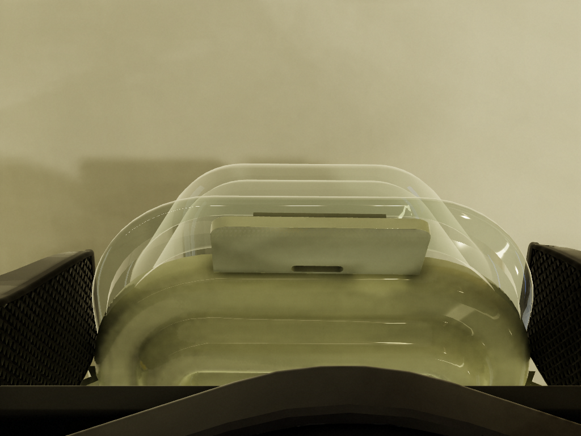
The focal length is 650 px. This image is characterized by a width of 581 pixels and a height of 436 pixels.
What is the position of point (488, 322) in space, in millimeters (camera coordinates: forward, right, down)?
(137, 42, 22)

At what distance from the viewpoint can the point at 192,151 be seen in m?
0.180

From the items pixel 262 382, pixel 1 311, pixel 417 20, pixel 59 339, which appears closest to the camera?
pixel 262 382

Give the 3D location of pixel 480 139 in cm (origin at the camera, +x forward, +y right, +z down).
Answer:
(18.1, 5.3, -2.2)

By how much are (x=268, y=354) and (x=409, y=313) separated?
0.100 ft

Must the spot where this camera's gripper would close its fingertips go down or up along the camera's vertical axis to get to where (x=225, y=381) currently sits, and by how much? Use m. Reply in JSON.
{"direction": "down", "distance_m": 0.019}

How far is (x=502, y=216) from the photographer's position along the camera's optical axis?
0.635ft

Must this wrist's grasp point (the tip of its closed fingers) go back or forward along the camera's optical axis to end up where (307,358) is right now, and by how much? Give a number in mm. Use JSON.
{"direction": "back", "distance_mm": 18}

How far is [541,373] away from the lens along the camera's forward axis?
14.1 centimetres

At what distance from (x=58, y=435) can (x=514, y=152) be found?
0.146m

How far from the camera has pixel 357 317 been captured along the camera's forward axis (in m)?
0.136

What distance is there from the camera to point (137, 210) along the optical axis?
190 millimetres

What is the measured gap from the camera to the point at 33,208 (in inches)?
7.44

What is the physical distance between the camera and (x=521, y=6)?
16.3 centimetres

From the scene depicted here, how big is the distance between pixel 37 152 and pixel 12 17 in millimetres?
37

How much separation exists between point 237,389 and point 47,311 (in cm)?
7.4

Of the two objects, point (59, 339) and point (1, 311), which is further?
point (59, 339)

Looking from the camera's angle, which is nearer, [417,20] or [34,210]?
[417,20]

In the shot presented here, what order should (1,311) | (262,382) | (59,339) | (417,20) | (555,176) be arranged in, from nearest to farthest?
(262,382), (1,311), (59,339), (417,20), (555,176)

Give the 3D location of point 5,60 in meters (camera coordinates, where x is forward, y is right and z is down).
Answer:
(0.167, -0.073, -0.040)

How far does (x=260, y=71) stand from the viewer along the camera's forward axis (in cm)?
16.9

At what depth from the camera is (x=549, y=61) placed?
0.559 ft

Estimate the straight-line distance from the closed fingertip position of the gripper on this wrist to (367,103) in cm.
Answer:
5.5

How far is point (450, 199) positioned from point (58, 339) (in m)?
0.115

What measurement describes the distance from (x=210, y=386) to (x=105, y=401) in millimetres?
13

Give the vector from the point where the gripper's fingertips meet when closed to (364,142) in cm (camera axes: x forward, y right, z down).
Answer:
(2.7, 1.5, -3.8)

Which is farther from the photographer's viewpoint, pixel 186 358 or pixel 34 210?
pixel 34 210
